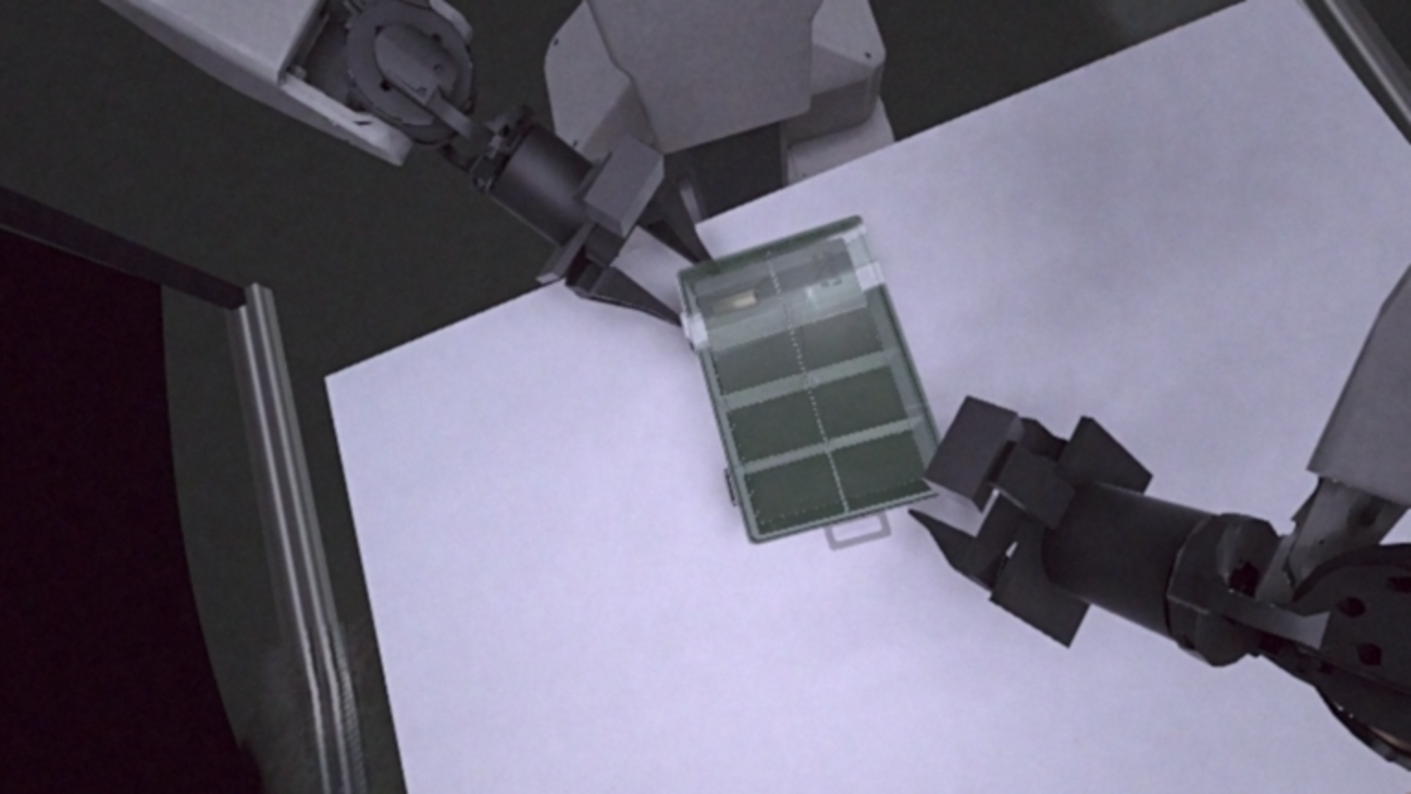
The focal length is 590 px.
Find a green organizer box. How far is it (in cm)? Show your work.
Location: (812, 346)
Opposite edges: (714, 423), (914, 362)
Size in pixels = √((914 - 714)² + (423 - 362)²) = 209 px
Actual size ≈ 13.4 cm
Distance from the camera = focal length × actual size / size in pixels = 590 × 13.4 / 209 = 37.8 cm
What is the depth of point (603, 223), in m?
0.321
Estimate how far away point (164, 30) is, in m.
0.304
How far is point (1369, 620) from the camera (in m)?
0.180
